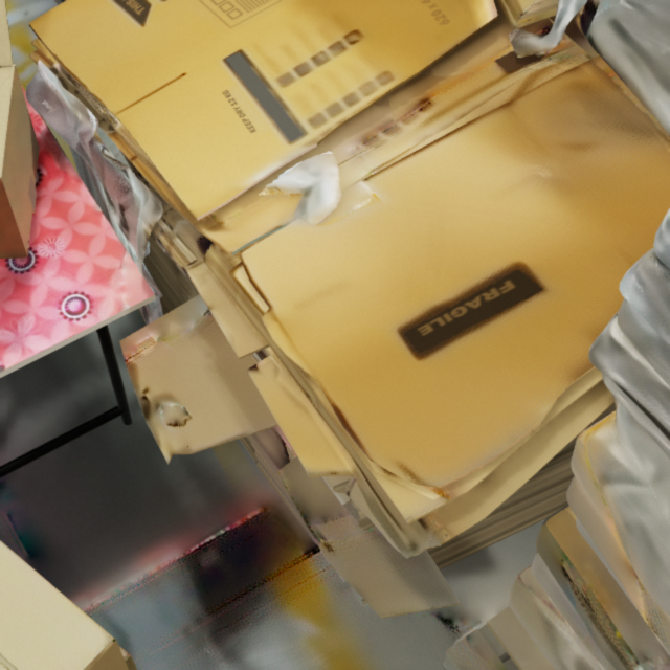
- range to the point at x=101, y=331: 9.7 ft
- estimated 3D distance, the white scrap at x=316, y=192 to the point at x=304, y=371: 1.1 ft
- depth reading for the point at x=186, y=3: 8.9 ft
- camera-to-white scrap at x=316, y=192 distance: 8.0 ft
